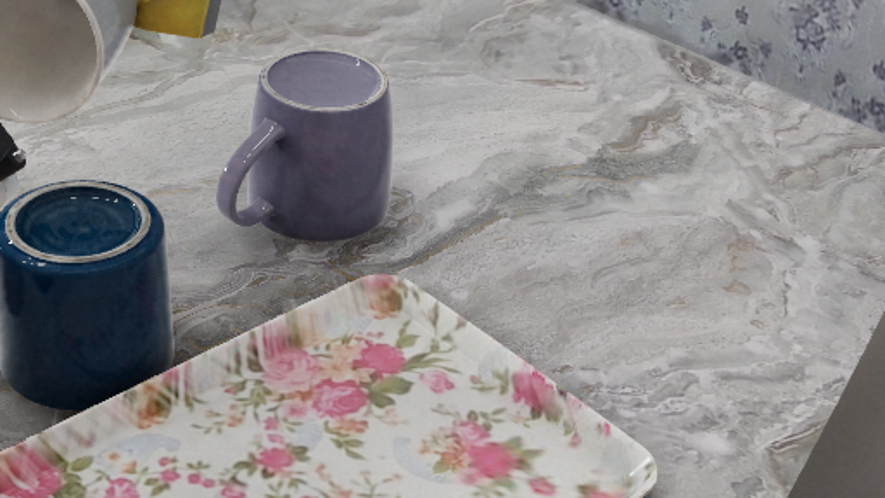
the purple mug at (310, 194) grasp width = 87 millimetres.
